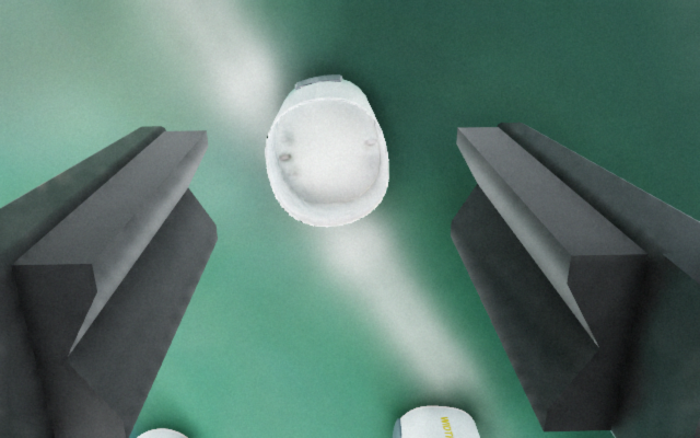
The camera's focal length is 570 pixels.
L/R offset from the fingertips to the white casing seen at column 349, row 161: Right 0.4 cm.
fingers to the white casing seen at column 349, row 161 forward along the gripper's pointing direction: 3.1 cm.
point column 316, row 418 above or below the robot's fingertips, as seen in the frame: Below.
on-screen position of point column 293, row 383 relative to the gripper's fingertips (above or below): Below.
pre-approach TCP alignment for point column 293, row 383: Left 1.4 cm / down 9.0 cm.
